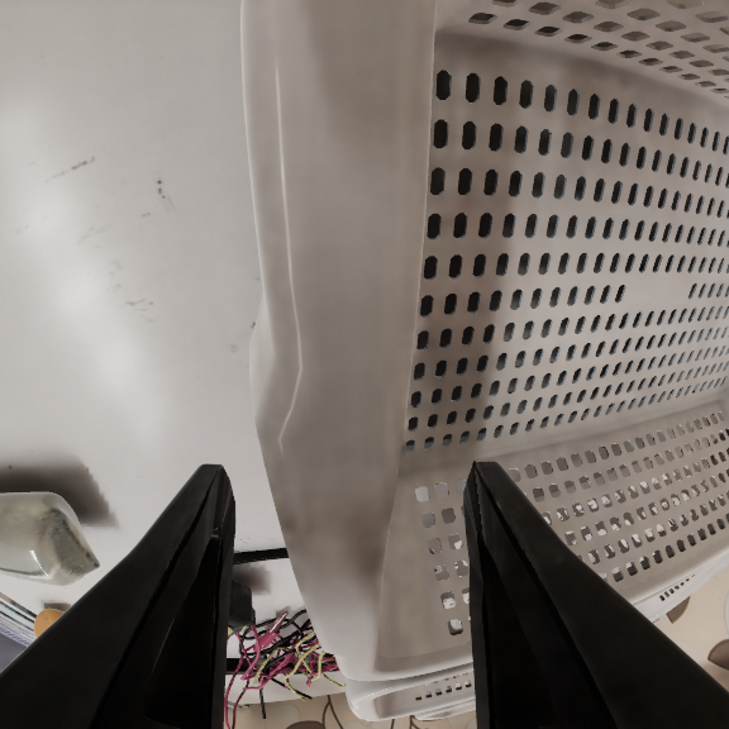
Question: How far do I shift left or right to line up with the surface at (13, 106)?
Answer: 10.4 centimeters to the left

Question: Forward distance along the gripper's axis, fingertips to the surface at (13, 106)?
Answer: about 6.2 centimeters

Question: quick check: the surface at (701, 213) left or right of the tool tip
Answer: right

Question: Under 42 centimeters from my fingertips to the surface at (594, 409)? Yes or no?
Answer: yes

